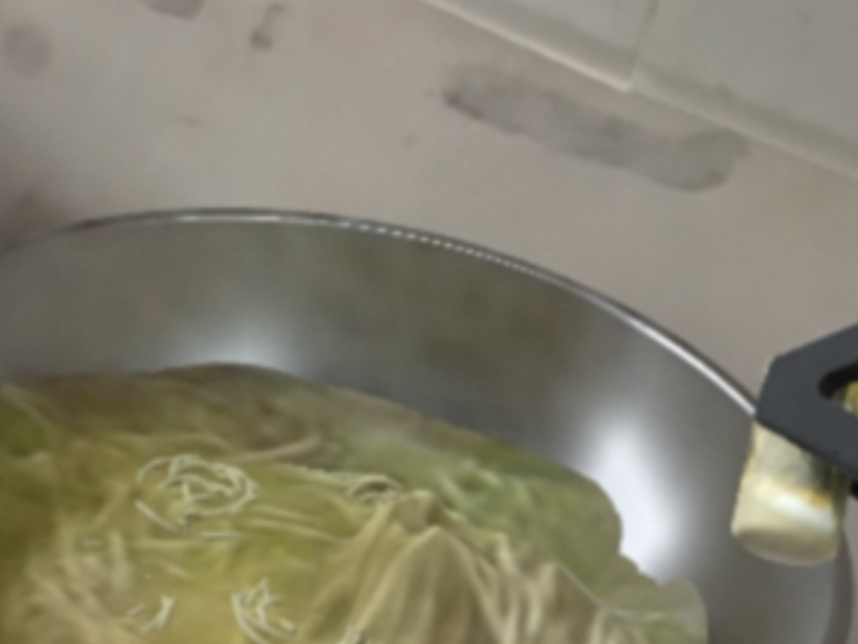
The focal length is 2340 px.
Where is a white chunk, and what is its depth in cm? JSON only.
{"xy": [808, 531], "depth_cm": 44.9}
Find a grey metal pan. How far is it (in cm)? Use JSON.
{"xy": [410, 383], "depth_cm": 82.1}
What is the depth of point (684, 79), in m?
0.84
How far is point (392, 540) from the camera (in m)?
0.71
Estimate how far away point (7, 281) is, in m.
0.77
